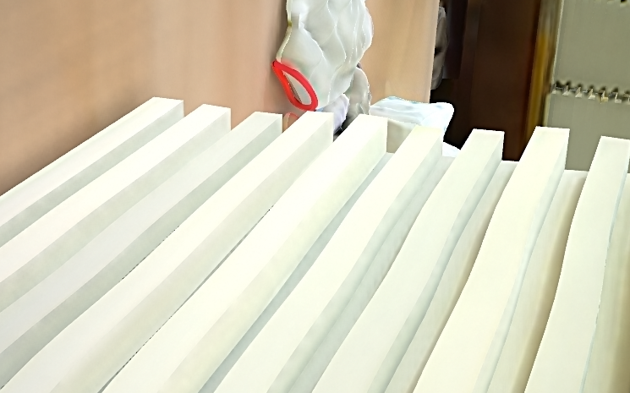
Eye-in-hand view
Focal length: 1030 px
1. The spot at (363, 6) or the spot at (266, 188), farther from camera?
the spot at (363, 6)
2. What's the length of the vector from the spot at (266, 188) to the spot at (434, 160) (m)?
0.101 m
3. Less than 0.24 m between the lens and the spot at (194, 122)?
no
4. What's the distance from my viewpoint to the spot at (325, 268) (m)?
0.416 m
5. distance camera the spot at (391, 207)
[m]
0.473 m
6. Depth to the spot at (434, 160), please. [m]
0.544 m
